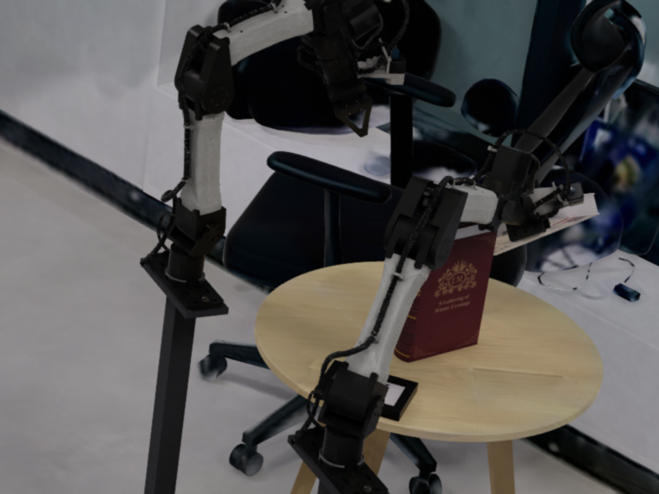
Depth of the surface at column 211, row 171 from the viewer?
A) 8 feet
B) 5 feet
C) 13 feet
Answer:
C
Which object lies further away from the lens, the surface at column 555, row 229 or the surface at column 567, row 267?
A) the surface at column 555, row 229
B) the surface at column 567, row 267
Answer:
B
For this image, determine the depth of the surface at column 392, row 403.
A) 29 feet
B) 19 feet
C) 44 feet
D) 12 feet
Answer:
D
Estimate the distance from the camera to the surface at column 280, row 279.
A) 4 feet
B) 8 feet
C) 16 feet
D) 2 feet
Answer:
C
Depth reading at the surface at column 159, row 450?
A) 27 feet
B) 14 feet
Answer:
B
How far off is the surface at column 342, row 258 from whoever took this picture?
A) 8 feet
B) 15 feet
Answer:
B
